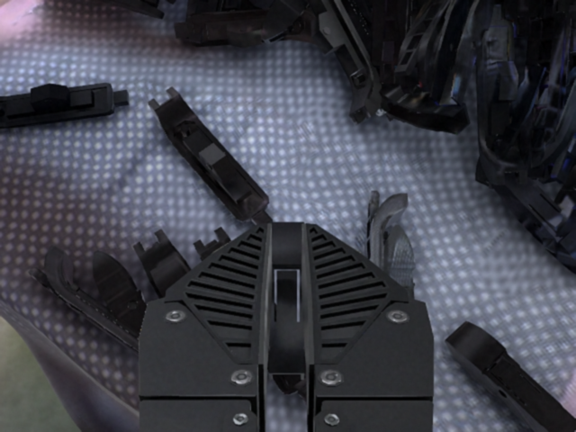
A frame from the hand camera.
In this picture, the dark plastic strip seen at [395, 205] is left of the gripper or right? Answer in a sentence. Aligning the TCP with the dark plastic strip seen at [395, 205] requires a shift to the right.
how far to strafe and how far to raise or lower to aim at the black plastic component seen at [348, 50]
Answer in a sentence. For a straight-on approach to the black plastic component seen at [348, 50], shift the end effector 2.8 cm to the right and 4.2 cm up.
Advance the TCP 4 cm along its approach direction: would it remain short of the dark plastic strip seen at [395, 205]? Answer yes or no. Yes
